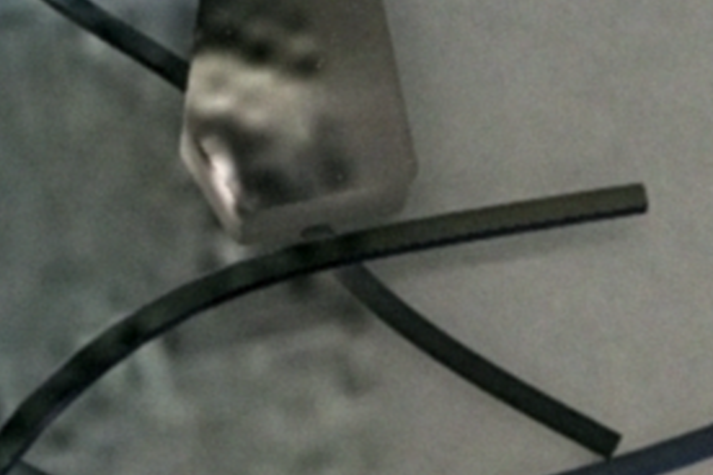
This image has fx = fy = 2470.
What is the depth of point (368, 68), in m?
0.552
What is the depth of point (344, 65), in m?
0.551
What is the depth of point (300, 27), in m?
0.553
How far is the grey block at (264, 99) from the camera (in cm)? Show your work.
Real size: about 4.8 cm
Edge pixels: (184, 116), (397, 73)
Size in the image = sqrt((397 - 184)^2 + (116 - 73)^2) = 217 px
Depth = focal length * real size / size in the image = 2470 * 4.8 / 217 = 54.6 cm
